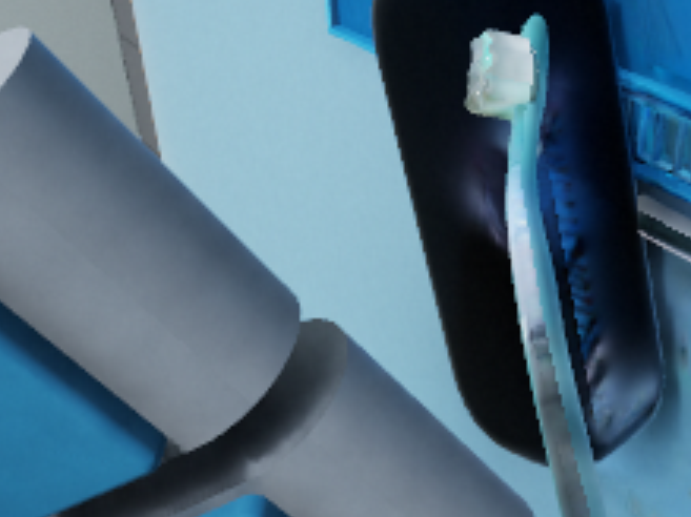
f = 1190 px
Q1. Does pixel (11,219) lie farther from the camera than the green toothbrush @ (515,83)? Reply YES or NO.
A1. NO.

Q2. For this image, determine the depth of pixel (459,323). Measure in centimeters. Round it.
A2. 32

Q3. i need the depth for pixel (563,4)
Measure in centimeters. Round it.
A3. 26

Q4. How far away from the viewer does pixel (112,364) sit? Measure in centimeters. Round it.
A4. 7

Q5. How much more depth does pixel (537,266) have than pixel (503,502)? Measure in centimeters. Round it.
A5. 8

